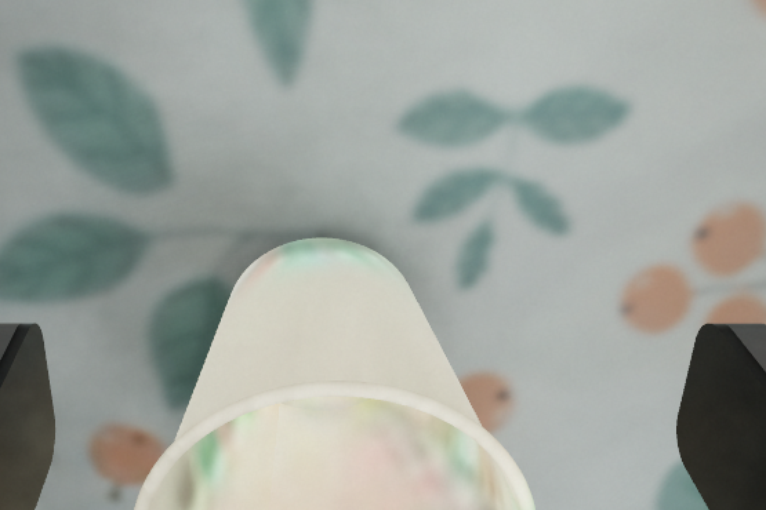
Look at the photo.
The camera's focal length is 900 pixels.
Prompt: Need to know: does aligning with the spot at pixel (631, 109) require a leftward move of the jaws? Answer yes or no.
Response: no

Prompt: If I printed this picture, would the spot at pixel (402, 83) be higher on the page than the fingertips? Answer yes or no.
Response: yes

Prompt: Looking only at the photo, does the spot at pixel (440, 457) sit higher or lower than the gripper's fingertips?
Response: lower

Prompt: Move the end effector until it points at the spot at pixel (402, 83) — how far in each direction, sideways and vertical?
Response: 1.6 centimetres right, then 0.6 centimetres up

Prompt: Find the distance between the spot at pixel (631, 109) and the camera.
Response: 21.9 centimetres

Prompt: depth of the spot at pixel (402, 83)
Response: 21.6 centimetres

